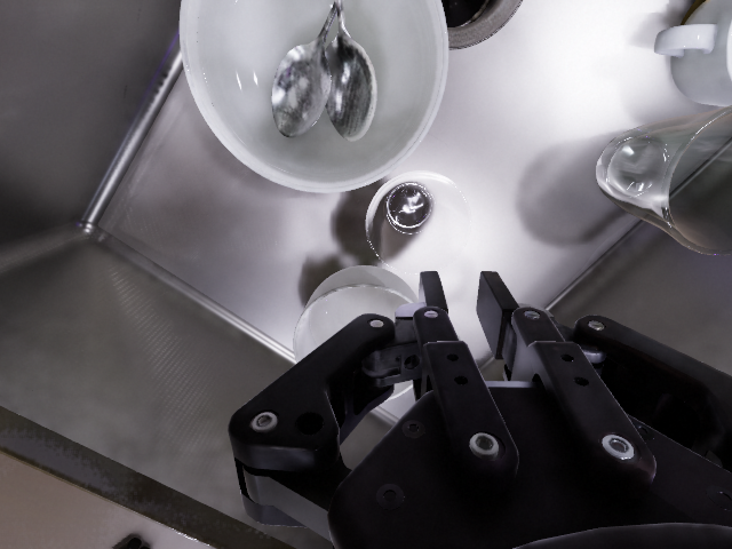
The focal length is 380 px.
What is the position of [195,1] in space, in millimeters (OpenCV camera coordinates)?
(-101, -163, 233)

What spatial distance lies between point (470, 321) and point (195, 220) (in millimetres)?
275

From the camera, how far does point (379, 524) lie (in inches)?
2.53

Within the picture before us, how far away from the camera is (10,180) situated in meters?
0.252

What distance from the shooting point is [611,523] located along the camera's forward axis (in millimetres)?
62

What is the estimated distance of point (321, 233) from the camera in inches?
13.74

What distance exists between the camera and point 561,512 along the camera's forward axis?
64 mm

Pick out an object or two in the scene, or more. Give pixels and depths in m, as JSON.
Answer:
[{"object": "clear glass", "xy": [662, 181], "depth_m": 0.209}, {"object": "small glass", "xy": [412, 207], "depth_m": 0.324}]

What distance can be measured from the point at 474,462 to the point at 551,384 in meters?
0.032

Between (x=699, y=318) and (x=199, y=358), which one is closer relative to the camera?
(x=699, y=318)

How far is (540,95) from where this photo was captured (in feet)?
0.982

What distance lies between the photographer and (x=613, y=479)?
64 millimetres

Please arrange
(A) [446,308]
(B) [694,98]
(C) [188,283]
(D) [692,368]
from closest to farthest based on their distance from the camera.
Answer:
(D) [692,368] → (A) [446,308] → (B) [694,98] → (C) [188,283]

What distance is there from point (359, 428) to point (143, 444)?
0.656 ft

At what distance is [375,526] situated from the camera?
0.209 feet

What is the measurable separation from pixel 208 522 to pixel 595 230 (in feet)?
1.217

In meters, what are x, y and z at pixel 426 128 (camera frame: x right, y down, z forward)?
(0.041, -0.098, 0.252)

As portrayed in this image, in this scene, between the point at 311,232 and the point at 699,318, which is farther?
the point at 311,232
